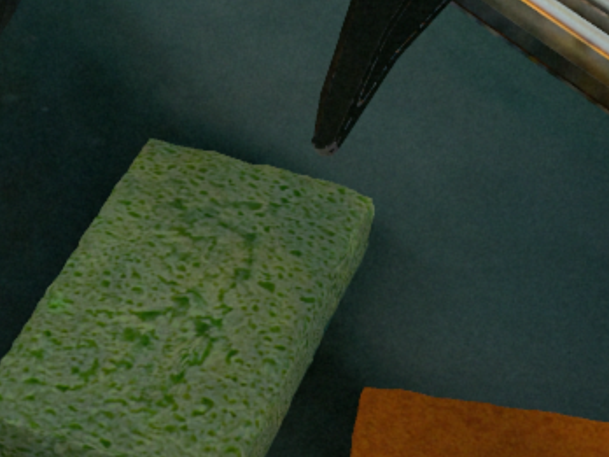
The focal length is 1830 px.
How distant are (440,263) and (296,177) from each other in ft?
0.156

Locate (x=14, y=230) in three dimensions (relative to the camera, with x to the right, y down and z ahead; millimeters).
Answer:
(-82, 0, 516)

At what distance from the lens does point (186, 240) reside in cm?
48.5

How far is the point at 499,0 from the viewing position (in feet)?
2.069

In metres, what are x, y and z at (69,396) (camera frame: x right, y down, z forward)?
(-0.057, 0.041, 0.441)

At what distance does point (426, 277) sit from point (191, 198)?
69 millimetres

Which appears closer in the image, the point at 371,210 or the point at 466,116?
the point at 371,210

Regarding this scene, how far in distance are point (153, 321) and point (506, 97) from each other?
0.166 m

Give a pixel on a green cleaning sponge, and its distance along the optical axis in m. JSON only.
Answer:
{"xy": [231, 270], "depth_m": 0.477}

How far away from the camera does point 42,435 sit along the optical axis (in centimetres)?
43.3

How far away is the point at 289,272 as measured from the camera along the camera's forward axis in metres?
0.477

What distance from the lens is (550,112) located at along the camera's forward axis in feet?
1.875

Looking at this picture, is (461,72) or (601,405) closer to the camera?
(601,405)

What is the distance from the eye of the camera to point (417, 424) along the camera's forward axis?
442 millimetres

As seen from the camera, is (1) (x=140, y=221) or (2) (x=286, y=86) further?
(2) (x=286, y=86)

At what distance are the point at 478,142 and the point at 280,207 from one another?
0.286 ft

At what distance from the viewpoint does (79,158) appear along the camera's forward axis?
0.541 meters

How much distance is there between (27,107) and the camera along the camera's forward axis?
1.831 feet
